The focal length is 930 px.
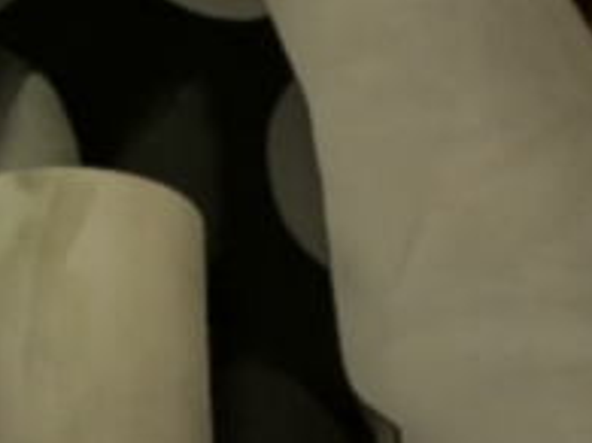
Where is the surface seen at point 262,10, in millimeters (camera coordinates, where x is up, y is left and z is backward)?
(87, 14, -381)

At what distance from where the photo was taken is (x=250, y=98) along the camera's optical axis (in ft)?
1.163

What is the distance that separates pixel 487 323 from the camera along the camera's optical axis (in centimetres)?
40.7

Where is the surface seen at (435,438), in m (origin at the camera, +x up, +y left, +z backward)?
(-0.081, -0.051, -0.385)

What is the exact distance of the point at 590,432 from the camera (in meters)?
0.396

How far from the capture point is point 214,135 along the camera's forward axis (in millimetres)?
339

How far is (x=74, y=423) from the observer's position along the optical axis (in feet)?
0.549

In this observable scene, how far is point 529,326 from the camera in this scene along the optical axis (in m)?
0.410

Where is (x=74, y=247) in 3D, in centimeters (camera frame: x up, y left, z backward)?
(-0.5, 4.4, -18.1)

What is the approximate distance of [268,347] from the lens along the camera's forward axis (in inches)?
11.89

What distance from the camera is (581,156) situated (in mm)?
457

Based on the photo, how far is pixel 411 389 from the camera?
15.40 inches
